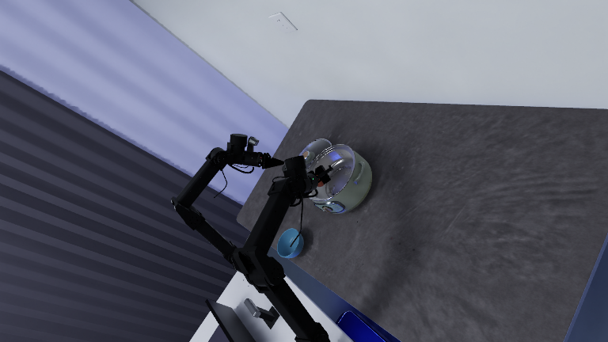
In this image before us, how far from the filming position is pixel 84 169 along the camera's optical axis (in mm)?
1946

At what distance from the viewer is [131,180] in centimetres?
211.1

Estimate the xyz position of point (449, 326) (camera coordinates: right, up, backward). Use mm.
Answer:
(363, -389, -868)

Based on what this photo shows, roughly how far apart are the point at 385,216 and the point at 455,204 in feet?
0.769

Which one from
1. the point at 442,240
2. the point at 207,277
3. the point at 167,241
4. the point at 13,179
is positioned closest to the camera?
the point at 442,240

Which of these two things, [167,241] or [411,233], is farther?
[167,241]

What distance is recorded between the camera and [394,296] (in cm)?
100.5

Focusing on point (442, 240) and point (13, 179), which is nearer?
point (442, 240)

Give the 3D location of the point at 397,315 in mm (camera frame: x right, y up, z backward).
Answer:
(262, -404, -971)

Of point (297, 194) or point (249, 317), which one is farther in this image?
point (249, 317)

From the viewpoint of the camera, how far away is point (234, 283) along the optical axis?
5.025 ft

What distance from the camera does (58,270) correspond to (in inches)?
78.03

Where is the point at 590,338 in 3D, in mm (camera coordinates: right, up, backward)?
(1030, -601, -1247)

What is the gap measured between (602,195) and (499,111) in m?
0.379

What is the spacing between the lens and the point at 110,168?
6.664ft

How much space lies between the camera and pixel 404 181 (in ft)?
3.888

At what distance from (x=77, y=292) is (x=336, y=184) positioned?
1.764 m

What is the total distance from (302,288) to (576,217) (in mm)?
1755

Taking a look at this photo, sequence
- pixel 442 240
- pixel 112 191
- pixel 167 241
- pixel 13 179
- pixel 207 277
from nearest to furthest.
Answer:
pixel 442 240 → pixel 13 179 → pixel 112 191 → pixel 167 241 → pixel 207 277

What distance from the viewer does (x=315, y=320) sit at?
115.3 centimetres

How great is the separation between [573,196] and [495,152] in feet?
0.771

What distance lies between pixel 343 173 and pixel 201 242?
1.479 metres

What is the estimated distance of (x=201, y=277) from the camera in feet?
8.181
